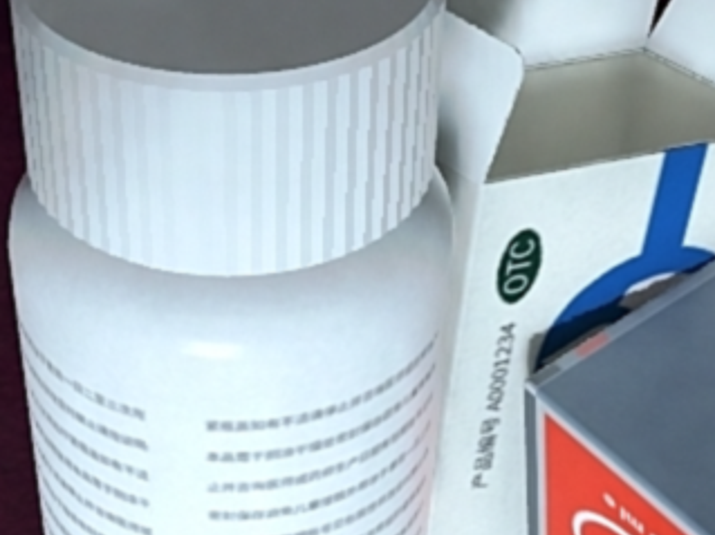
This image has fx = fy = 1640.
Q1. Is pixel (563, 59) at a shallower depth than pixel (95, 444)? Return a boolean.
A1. false

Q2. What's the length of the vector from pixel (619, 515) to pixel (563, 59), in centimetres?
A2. 4 centimeters

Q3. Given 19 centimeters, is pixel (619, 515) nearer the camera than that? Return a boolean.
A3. true

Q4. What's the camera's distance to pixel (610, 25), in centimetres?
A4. 15 centimeters

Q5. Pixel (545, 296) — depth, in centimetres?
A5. 14 centimeters

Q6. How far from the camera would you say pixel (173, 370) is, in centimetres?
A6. 11 centimeters

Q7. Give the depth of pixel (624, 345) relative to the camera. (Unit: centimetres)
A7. 14 centimeters

